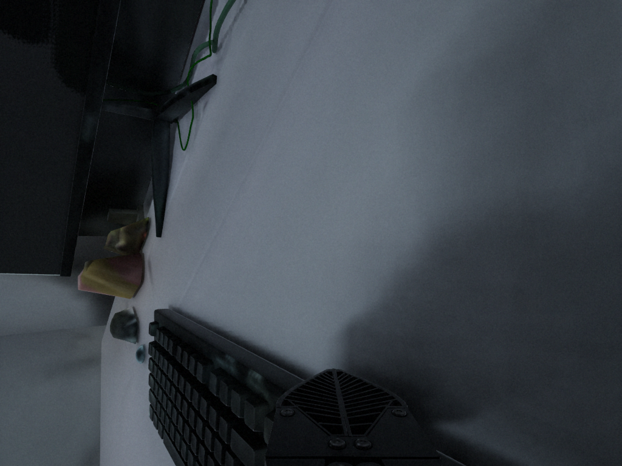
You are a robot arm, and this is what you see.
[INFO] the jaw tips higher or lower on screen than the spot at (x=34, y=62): lower
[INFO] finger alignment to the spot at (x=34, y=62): 29.1 cm to the left, 26.7 cm up
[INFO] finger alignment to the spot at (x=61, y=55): 26.6 cm to the left, 27.6 cm up
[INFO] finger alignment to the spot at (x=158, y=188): 25.0 cm to the left, 18.3 cm up
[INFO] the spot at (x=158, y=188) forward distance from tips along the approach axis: 32.0 cm
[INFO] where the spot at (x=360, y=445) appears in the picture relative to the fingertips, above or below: below
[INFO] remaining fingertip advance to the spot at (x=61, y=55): 13.8 cm
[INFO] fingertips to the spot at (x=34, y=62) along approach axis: 13.6 cm
